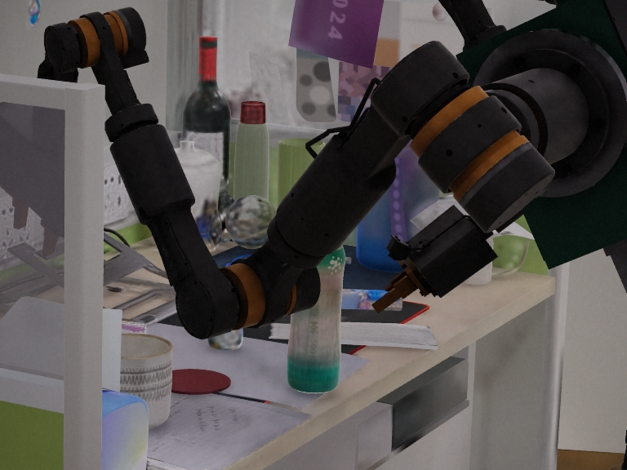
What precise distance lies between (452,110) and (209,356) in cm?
74.1

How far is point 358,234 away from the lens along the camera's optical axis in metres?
2.912

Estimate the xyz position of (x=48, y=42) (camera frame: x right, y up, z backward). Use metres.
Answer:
(-0.273, 0.199, -2.102)

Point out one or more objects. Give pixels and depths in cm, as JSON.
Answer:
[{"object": "grey laptop stand", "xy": [117, 267], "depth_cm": 270.2}, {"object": "flat white slab", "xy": [418, 333], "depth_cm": 257.9}, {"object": "pale green bottle", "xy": [248, 149], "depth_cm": 299.7}]

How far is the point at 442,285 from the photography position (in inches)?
98.16

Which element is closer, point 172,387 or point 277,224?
point 277,224

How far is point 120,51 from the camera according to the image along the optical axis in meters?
2.122

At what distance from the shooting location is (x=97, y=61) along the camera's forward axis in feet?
6.926

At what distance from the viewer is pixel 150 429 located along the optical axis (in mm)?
2191

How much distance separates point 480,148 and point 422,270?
709mm

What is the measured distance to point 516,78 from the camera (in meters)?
1.925

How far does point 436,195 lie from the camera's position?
2886 mm

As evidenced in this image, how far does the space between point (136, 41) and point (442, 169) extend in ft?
1.496

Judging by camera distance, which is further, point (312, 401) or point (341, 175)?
point (312, 401)

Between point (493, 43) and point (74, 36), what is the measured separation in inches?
16.82

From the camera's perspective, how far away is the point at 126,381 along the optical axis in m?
2.159

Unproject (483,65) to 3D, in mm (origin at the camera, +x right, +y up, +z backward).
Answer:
(170, 169, -2034)

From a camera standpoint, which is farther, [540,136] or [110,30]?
[110,30]
